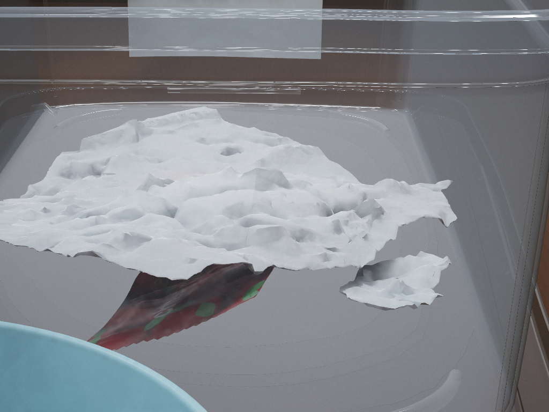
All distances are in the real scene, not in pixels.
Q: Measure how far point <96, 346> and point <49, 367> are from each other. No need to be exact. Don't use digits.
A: one centimetre
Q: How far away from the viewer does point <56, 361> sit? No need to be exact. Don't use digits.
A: nineteen centimetres
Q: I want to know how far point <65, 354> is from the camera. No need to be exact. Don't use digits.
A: nineteen centimetres
